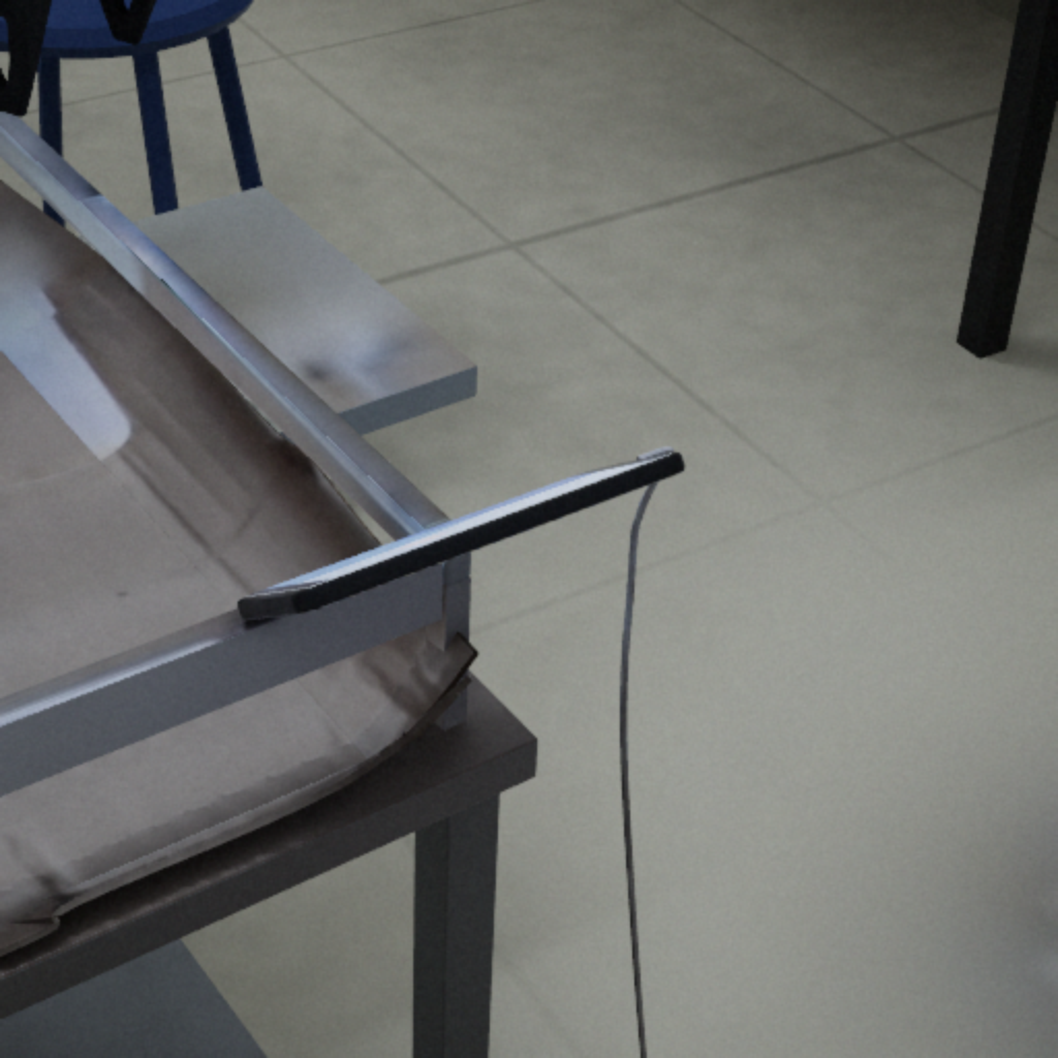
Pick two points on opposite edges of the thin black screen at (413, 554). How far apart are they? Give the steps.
Physical size ≈ 17.4 cm
Edges: (242, 617), (681, 456)
Size in the image = sqrt((681 - 242)^2 + (617 - 456)^2) = 468 px
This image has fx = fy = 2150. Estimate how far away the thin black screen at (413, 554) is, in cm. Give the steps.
Distance from the camera = focal length * physical size / size in the image = 2150 * 17.4 / 468 = 79.9 cm
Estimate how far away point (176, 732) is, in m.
0.90
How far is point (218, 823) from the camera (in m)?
0.85
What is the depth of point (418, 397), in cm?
117.3
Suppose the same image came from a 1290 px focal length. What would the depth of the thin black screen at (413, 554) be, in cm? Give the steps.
Distance from the camera = focal length * physical size / size in the image = 1290 * 17.4 / 468 = 48.0 cm
